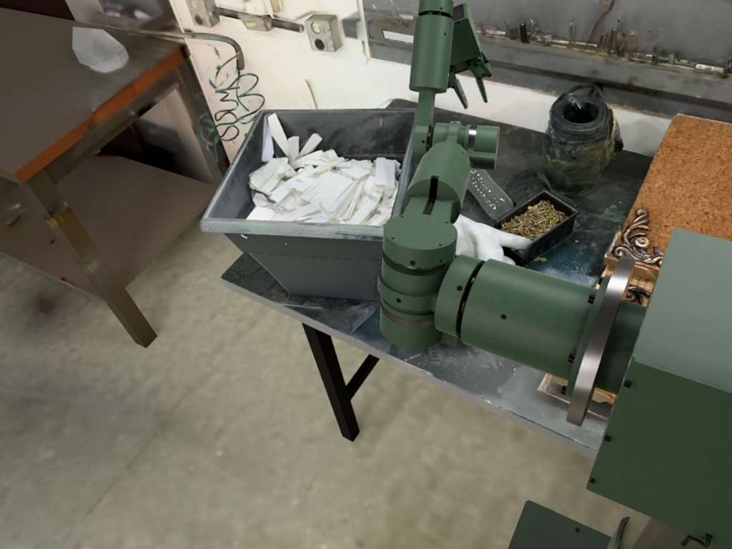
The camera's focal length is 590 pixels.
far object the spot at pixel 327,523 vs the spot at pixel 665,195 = the spot at pixel 327,523
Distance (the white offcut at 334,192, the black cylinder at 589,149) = 58 cm
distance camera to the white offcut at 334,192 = 122 cm
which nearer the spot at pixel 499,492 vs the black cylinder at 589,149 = the black cylinder at 589,149
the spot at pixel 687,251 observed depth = 58 cm
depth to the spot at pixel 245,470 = 216 cm
